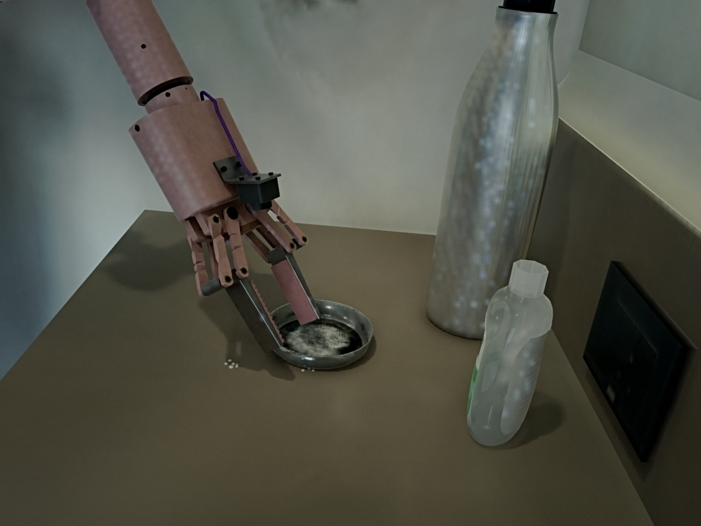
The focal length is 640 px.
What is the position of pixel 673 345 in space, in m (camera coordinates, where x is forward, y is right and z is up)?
(0.394, 0.200, -0.051)

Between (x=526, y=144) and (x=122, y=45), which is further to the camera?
(x=526, y=144)

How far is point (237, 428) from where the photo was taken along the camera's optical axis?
1.520 ft

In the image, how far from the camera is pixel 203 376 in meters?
0.52

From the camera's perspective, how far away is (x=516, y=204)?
1.776 feet

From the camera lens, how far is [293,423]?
47.3 centimetres

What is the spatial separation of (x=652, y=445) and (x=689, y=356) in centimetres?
7.0

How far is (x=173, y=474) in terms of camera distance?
41.8cm

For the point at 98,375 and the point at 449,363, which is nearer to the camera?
the point at 98,375

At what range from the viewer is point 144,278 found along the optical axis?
652 millimetres

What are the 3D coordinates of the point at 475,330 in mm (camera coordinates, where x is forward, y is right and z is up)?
(595, 117, -63)

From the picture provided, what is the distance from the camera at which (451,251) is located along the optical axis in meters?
0.58

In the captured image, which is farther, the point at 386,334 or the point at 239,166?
the point at 386,334

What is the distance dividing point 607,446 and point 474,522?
142mm

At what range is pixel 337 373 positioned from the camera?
1.752ft

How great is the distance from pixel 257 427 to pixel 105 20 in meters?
0.33

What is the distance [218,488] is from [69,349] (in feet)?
0.67
